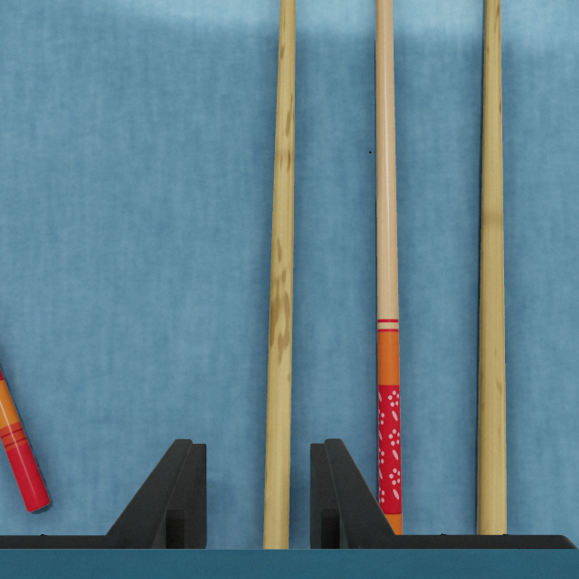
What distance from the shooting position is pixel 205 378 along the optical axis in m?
0.208

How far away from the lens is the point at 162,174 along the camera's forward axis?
0.213 metres

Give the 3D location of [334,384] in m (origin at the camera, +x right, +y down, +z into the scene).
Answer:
(0.012, 0.026, 0.208)

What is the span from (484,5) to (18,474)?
0.182 m

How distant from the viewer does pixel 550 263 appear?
0.211 m

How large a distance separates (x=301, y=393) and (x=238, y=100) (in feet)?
0.275

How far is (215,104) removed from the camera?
0.705 ft

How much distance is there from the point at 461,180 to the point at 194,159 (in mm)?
75

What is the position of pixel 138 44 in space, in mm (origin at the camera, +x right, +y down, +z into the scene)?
(-43, -70, 216)

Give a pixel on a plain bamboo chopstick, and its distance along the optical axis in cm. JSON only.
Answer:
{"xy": [489, 291], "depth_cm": 20.5}

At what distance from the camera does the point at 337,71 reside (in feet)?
0.709

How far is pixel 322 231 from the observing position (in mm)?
212

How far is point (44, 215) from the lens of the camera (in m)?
0.212

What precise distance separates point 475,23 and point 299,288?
92 mm

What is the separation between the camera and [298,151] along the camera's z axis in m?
0.214
